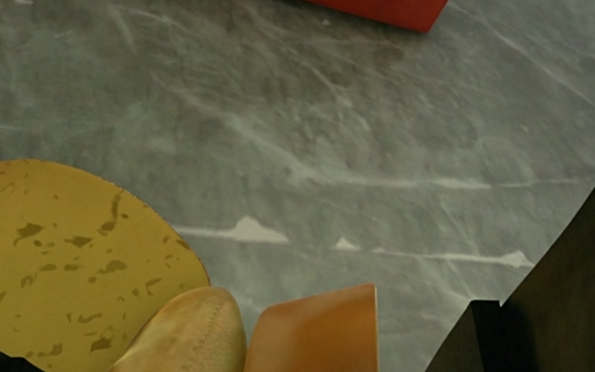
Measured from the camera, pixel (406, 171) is 261 mm away.
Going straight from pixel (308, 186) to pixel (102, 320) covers 109 mm.
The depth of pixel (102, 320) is 149 mm.
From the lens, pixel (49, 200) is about 161 mm away.
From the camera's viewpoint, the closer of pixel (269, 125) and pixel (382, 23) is pixel (269, 125).
